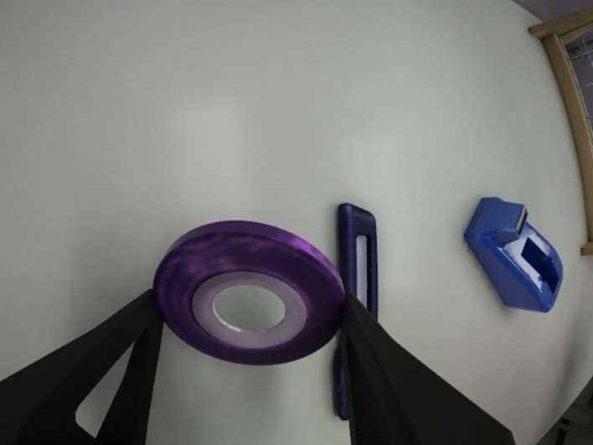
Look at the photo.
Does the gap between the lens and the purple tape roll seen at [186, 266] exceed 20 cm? no
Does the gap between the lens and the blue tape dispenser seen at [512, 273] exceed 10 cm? yes
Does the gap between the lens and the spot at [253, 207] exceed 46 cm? no
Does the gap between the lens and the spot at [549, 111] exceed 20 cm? yes
